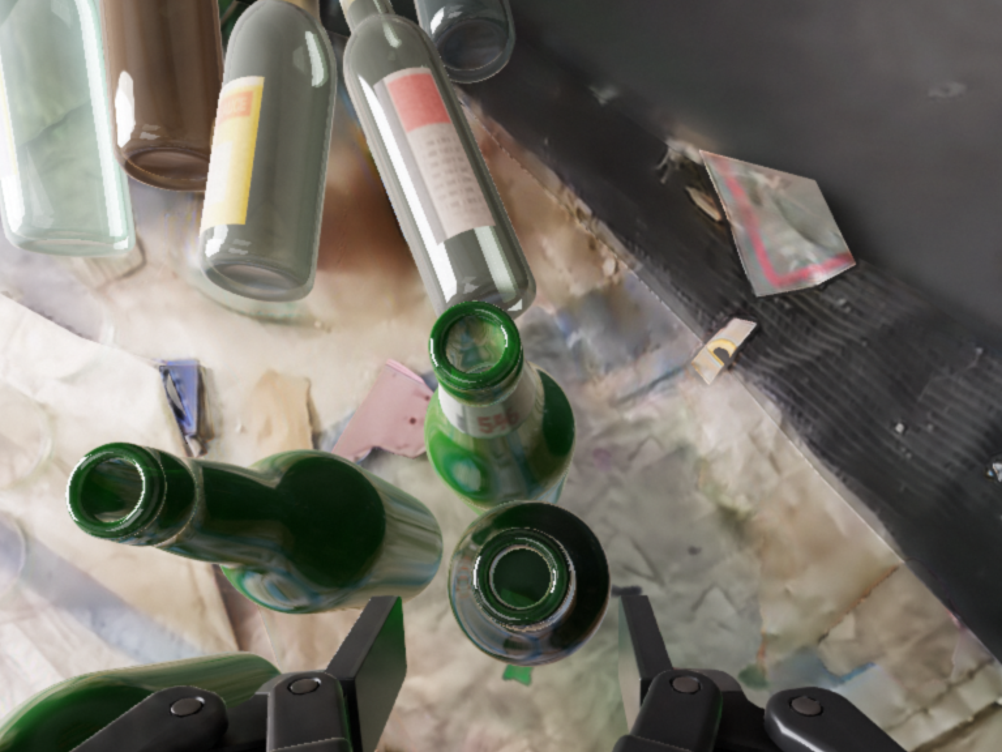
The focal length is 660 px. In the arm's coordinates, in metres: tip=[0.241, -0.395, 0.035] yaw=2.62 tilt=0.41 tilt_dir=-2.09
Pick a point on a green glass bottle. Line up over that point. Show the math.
Green glass bottle: pixel (475, 419)
Where the gripper would land: (514, 623)
Gap right in the image ≈ -0.015 m
Gap up in the image ≈ 0.062 m
Image right, in the arm's axes = (cos(yaw), sin(yaw)) = (cos(2.62), sin(2.62)) = (-0.867, 0.498)
Image up, in the arm's axes = (-sin(yaw), cos(yaw)) = (-0.498, -0.867)
Move = gap right × image right + gap up × image up = -0.015 × (-0.867, 0.498) + 0.062 × (-0.498, -0.867) = (-0.018, -0.061) m
Goal = tip + move = (0.241, -0.395) + (-0.018, -0.061) = (0.223, -0.456) m
Length of the move = √((-0.018)² + (-0.061)²) = 0.064 m
Lined up before the move (within 0.02 m)? 0.064 ≥ 0.02, so no
